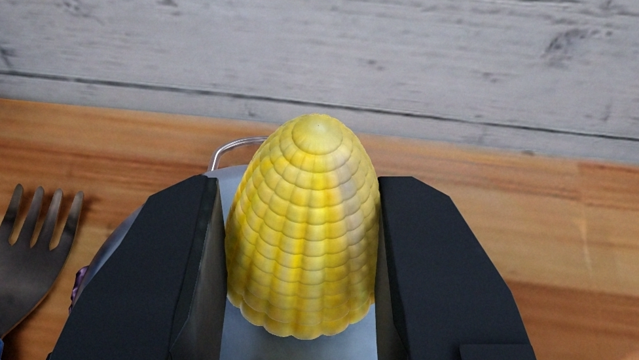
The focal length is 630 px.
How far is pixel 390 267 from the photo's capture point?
0.089 metres

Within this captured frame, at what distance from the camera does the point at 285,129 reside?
0.311 feet

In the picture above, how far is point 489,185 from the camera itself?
211mm

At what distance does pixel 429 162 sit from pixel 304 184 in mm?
130

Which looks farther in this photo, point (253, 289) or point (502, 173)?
point (502, 173)

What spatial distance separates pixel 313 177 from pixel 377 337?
0.032 metres

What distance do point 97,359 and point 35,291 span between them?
0.127 metres

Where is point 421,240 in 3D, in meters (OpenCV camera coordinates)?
(0.015, 0.009, 0.093)

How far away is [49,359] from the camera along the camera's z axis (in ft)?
0.247

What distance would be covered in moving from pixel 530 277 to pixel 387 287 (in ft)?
0.386

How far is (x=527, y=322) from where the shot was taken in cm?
18.4

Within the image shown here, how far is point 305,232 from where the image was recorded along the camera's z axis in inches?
3.79

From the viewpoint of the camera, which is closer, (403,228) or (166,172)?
(403,228)

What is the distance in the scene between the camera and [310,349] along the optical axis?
5.46 inches

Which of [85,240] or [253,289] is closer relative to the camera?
[253,289]

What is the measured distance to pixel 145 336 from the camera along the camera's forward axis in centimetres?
7.8

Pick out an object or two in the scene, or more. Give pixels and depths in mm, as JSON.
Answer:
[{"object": "fork", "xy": [11, 298], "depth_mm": 185}, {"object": "yellow toy food", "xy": [327, 207], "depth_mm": 94}]

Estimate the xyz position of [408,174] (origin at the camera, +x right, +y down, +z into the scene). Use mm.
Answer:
(30, -2, 213)
